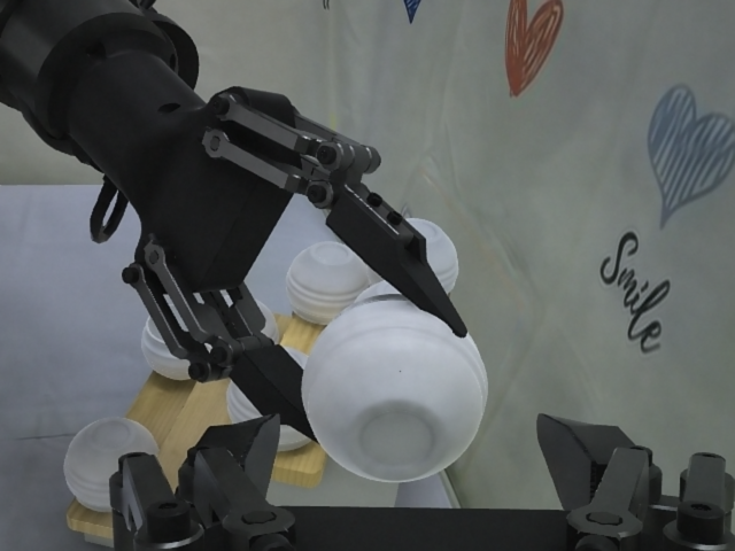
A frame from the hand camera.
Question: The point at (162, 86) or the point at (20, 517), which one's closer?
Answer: That would be the point at (162, 86).

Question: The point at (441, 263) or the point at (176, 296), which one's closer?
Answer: That would be the point at (176, 296).

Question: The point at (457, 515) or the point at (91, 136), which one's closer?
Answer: That would be the point at (457, 515).

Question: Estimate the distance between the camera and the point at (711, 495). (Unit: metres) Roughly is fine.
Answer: Roughly 0.13 m from the viewpoint.

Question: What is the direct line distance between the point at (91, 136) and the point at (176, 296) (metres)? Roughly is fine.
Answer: ~0.07 m

